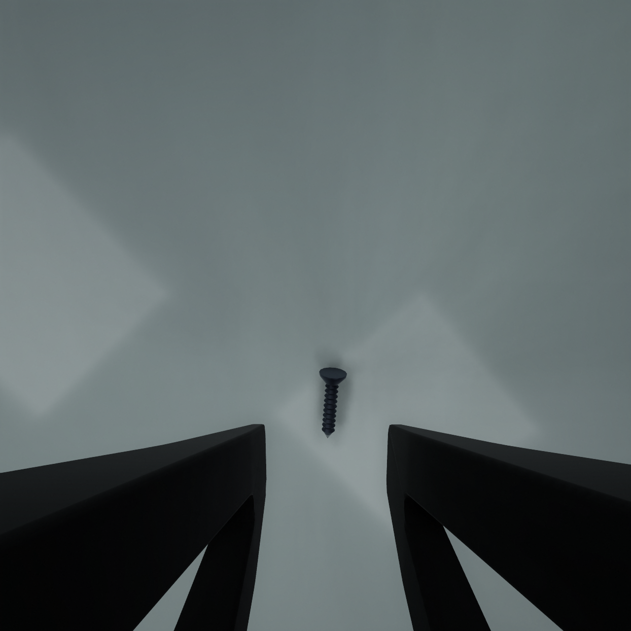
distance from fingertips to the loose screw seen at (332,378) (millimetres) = 23
